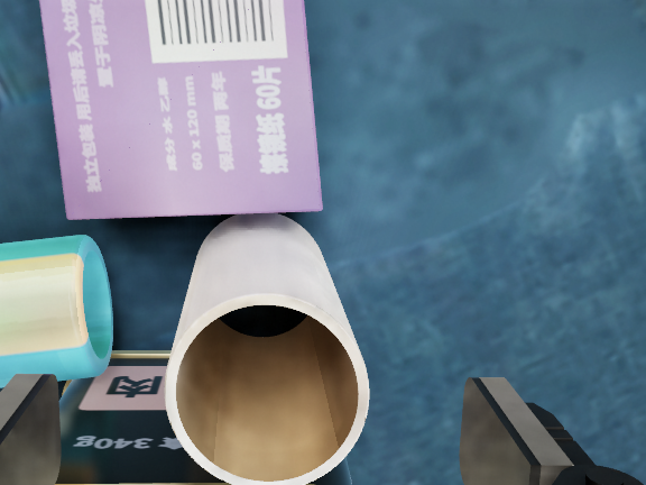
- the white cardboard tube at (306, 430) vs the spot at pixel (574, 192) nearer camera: The white cardboard tube at (306, 430).
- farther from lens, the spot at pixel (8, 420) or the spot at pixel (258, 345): The spot at pixel (258, 345).
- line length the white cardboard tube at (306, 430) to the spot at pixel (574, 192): 5 inches.
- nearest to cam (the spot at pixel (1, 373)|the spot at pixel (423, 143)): The spot at pixel (1, 373).
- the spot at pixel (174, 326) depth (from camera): 10 inches.
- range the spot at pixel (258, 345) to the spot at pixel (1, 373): 3 inches.
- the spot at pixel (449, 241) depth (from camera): 10 inches.
